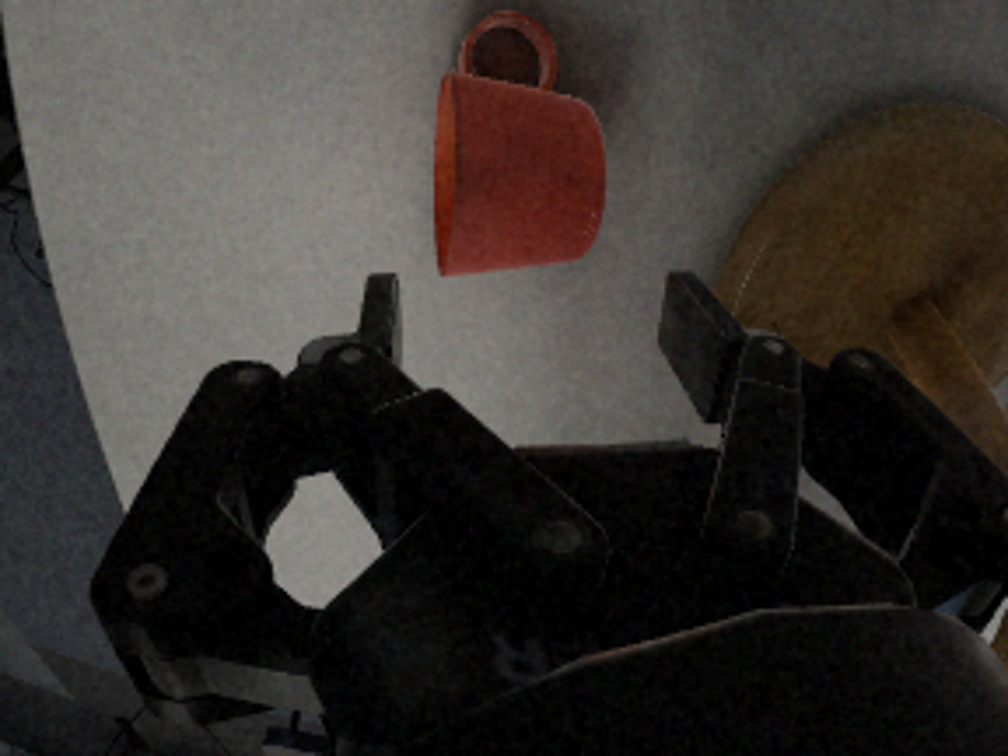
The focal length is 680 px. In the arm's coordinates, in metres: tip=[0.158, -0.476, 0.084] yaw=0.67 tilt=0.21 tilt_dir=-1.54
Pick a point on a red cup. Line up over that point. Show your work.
Red cup: pixel (533, 141)
Spot straight below the gripper: (527, 263)
Error right in the image ≈ 0.000 m
Error up in the image ≈ 0.035 m
Image right, in the arm's axes = (cos(yaw), sin(yaw)) = (cos(0.67), sin(0.67)) = (0.784, 0.621)
Image up, in the arm's axes = (-sin(yaw), cos(yaw)) = (-0.621, 0.784)
Move = error right · image right + error up · image up = 0.000 · (0.784, 0.621) + 0.035 · (-0.621, 0.784) = (-0.022, 0.027) m
New position = tip + move = (0.158, -0.476) + (-0.022, 0.027) = (0.136, -0.449) m
Length of the move = √((-0.022)² + 0.027²) = 0.035 m
Lined up to begin with (within 0.02 m)? 0.035 ≥ 0.02, so no
